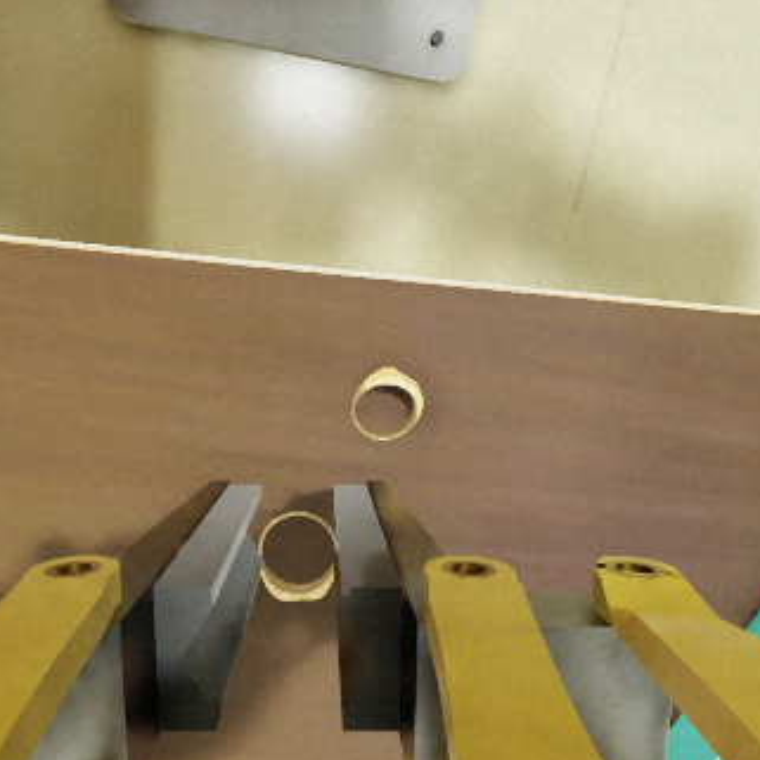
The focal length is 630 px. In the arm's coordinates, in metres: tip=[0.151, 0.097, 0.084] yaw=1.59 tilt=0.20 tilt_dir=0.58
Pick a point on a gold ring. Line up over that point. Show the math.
Gold ring: at (413, 391)
Where the gripper would land: (287, 466)
Offset right in the image ≈ 0.034 m
Offset up in the image ≈ 0.023 m
Image right, in the arm's axes = (cos(yaw), sin(yaw)) = (cos(1.59), sin(1.59)) = (-0.019, 1.000)
Image up, in the arm's axes = (-sin(yaw), cos(yaw)) = (-1.000, -0.019)
Move = offset right × image right + offset up × image up = 0.034 × (-0.019, 1.000) + 0.023 × (-1.000, -0.019) = (-0.024, 0.034) m
Target = tip + move = (0.151, 0.097) + (-0.024, 0.034) = (0.127, 0.131) m
Length of the move = √((-0.024)² + 0.034²) = 0.042 m
Already lined up (within 0.02 m)? 0.042 ≥ 0.02, so no
